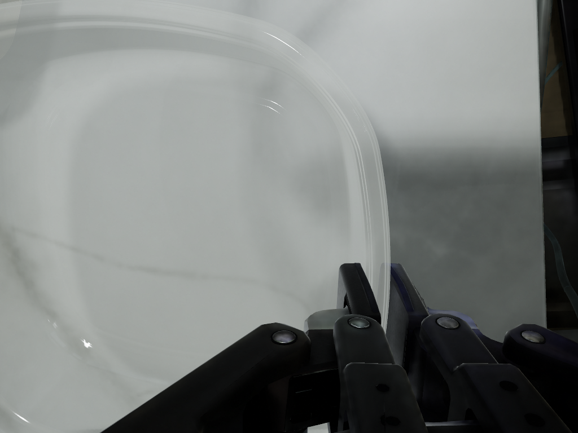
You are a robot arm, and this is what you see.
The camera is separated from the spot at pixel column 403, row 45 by two hundred twenty-nine millimetres.
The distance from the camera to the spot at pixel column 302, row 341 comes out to one hundred seventeen millimetres.
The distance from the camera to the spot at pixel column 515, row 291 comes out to two hundred forty-nine millimetres.
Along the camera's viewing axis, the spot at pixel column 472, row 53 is two hundred twenty-four millimetres out.
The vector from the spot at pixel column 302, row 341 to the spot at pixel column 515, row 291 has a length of one hundred sixty-seven millimetres.
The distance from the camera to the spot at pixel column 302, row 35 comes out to two hundred thirty-eight millimetres.
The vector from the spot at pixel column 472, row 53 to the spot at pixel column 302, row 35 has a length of seventy-three millimetres.
